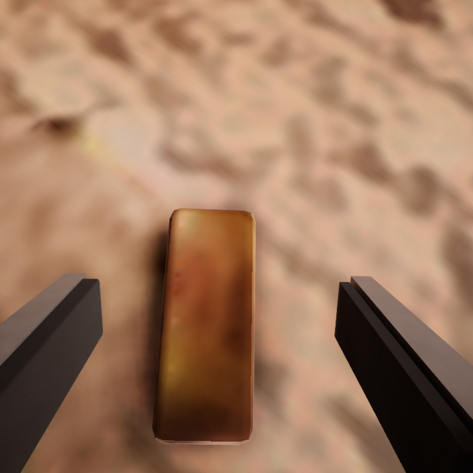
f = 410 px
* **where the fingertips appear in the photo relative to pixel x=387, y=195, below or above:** below
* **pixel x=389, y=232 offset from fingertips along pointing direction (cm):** 3.6
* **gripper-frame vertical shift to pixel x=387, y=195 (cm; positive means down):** -1.6
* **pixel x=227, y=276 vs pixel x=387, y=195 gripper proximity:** pixel x=227, y=276
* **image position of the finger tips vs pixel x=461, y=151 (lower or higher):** lower
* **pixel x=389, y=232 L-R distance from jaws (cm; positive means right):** +4.8
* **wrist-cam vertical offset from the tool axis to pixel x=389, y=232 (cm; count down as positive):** -0.6
